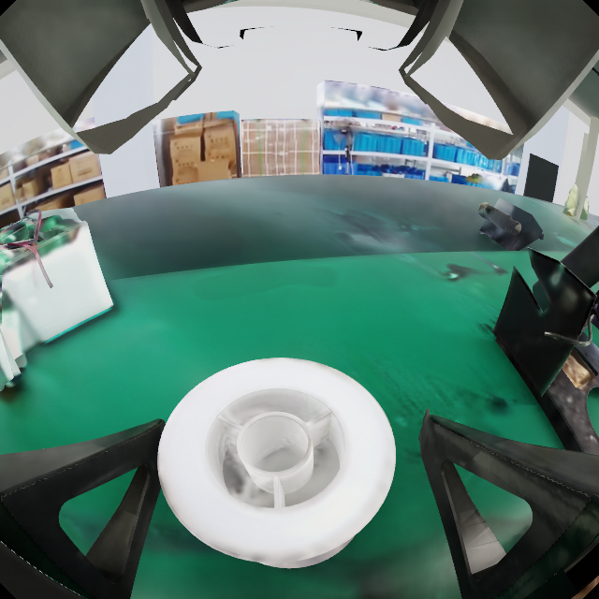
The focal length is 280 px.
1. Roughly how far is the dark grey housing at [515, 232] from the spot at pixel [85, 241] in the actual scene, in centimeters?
Estimated: 54.4 cm.
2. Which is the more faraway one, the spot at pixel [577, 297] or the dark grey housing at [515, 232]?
The dark grey housing at [515, 232].
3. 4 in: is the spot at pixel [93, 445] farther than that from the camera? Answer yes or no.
no
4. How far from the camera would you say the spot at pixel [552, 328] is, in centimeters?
The camera is 12.1 cm from the spot at pixel [552, 328].
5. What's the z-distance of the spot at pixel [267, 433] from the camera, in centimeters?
Roughly 8.2 cm.
